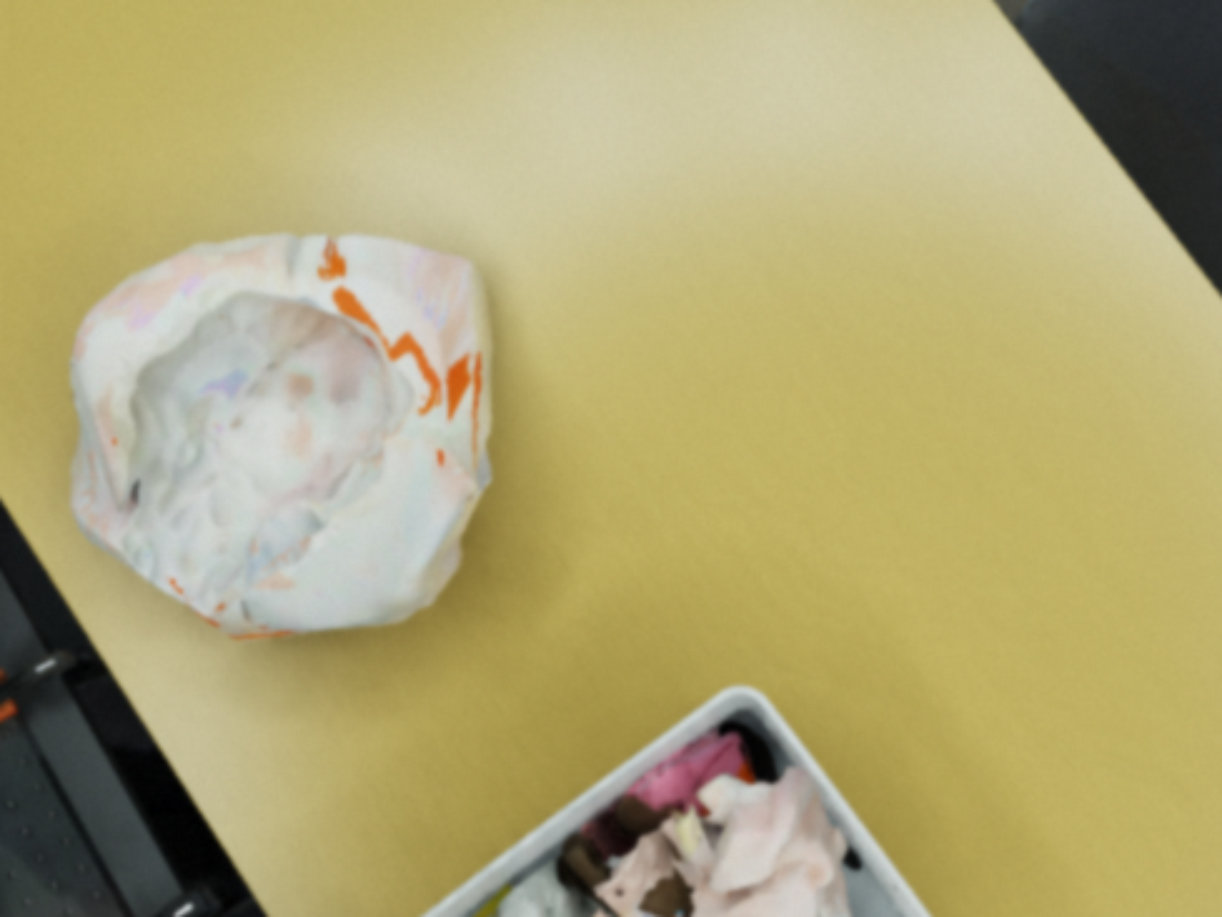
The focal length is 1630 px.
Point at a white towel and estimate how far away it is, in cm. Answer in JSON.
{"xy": [552, 913], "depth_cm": 123.1}
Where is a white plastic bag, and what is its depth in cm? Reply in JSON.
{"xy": [239, 442], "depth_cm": 130.6}
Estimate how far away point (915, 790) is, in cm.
128.4
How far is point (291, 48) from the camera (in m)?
1.383
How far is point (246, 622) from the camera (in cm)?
122.6
